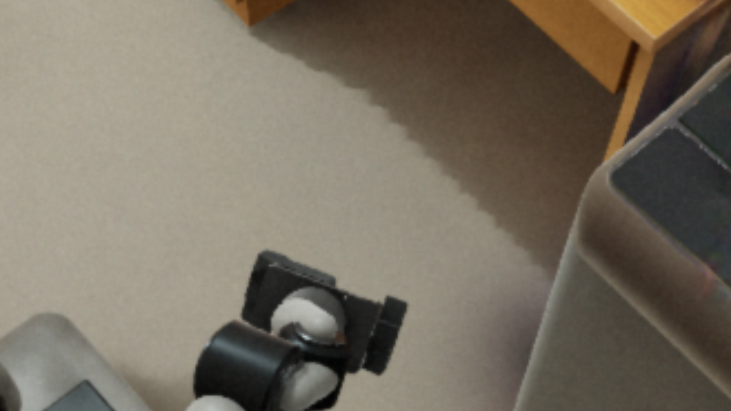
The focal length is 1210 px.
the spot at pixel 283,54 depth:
2.17 m
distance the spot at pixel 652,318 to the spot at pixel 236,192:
1.06 m
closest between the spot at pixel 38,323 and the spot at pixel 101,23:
The spot at pixel 38,323
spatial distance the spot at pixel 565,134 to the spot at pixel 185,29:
0.69 m
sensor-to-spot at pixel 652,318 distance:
1.09 m
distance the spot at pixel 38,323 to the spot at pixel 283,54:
0.69 m
